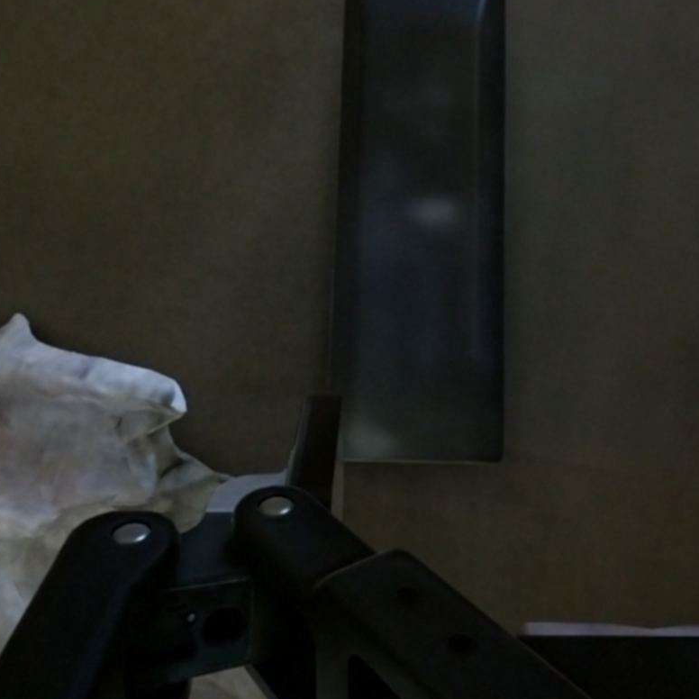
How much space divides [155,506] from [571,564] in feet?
0.452

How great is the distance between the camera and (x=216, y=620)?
0.110 meters

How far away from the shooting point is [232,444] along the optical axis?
0.958 feet

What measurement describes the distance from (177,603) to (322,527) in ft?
0.068

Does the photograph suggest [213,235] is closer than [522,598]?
No

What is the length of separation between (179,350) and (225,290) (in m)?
0.027

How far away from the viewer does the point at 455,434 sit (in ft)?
0.764

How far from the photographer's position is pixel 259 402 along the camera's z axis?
292 mm

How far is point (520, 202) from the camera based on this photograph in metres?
0.290

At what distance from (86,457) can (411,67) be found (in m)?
0.151

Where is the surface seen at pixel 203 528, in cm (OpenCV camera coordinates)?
(-2.1, 2.5, 11.9)

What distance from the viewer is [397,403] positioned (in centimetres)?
23.6

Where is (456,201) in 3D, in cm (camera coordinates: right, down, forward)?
(3.2, -4.4, 24.3)

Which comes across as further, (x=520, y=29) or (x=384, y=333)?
(x=520, y=29)

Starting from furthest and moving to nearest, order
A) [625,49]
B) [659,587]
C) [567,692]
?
[625,49] > [659,587] > [567,692]

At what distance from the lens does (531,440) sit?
0.279 m

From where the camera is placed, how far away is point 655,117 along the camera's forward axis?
29.1 centimetres
